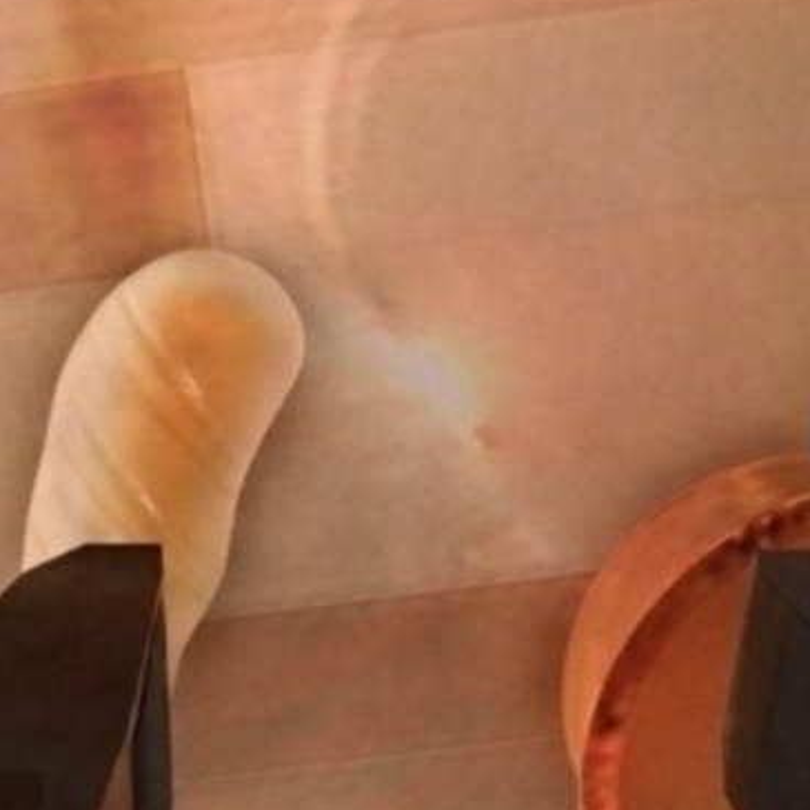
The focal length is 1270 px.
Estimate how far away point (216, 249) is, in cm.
20.2
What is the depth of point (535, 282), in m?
0.20
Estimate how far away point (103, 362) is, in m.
0.18
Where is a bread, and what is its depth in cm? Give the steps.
Location: (214, 378)
Edges: (49, 422), (239, 493)
Size in pixels = sqrt((239 - 49)^2 + (493 - 422)^2) = 203 px
Actual size ≈ 3.1 cm
Distance = focal length * actual size / size in pixels = 1270 * 3.1 / 203 = 19.4 cm
